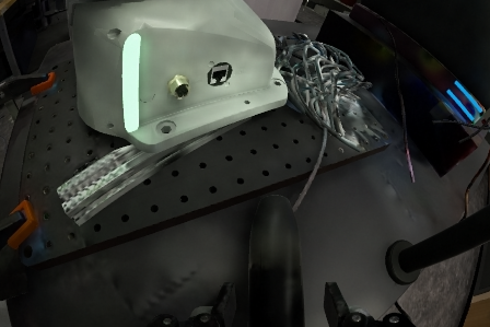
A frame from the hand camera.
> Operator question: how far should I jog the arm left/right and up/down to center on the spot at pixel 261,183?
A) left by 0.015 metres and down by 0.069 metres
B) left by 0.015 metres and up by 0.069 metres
B)
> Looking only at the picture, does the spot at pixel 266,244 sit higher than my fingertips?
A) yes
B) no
A)
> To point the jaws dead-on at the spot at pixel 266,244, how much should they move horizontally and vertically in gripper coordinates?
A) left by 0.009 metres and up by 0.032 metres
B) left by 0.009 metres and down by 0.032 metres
A)
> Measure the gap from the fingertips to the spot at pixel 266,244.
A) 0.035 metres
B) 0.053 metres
A)
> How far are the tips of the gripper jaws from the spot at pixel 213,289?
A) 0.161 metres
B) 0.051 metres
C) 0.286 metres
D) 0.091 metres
B)
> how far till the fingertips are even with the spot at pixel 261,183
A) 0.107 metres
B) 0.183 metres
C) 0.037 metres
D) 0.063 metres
D)
